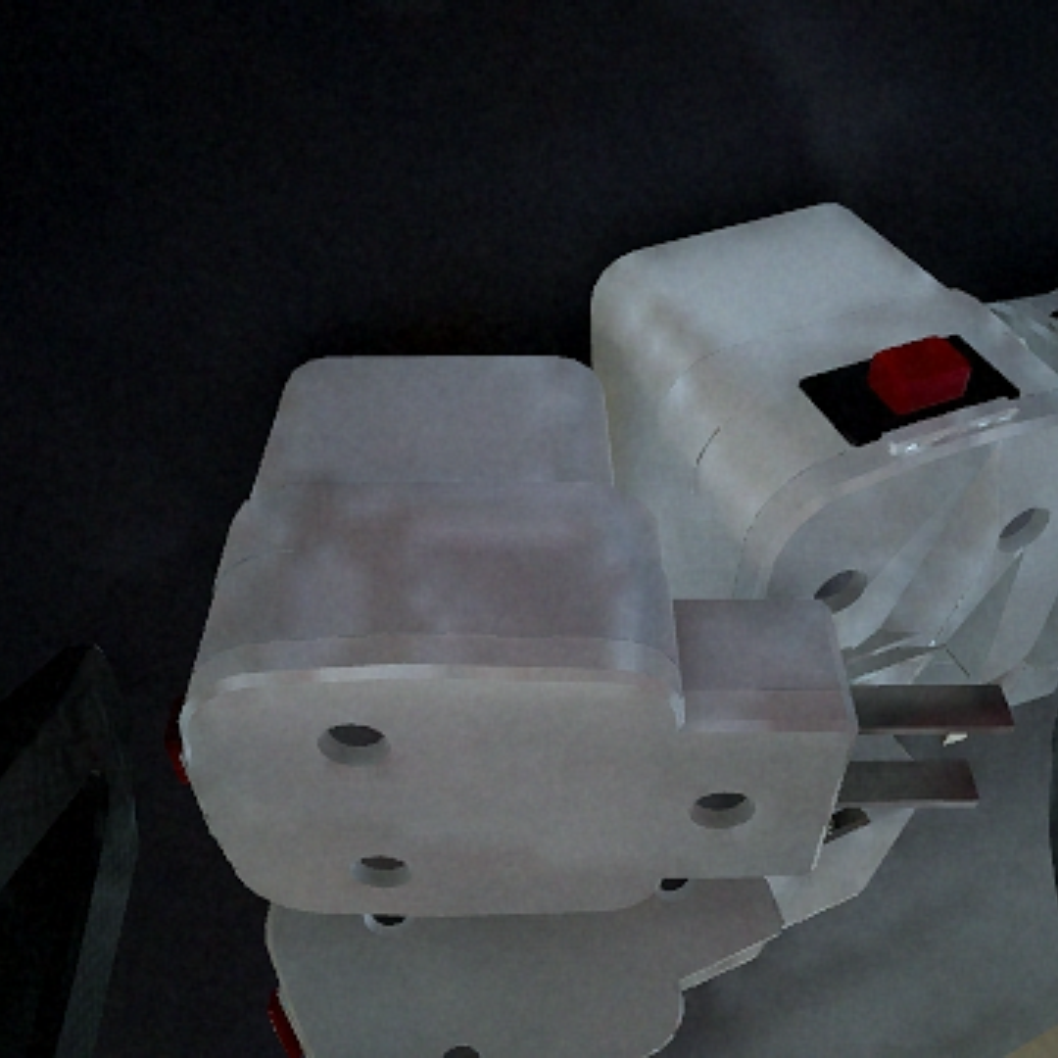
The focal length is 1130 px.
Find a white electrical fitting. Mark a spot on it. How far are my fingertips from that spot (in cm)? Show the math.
Where the fingertips would meet: at (586, 698), depth ≈ 11.4 cm
White electrical fitting: at (442, 762), depth ≈ 10.1 cm
Forward = object depth - fingertip depth = 10.1 - 11.4 = -1.3 cm
Right of the fingertips ≈ -1.3 cm
Down from the fingertips ≈ 0.4 cm
Total distance = sqrt(forward^2 + right^2 + down^2) = sqrt((-1.3)^2 + (-1.3)^2 + 0.4^2) = 1.9 cm
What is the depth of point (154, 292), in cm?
11.8
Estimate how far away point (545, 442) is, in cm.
11.6
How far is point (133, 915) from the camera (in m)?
0.19
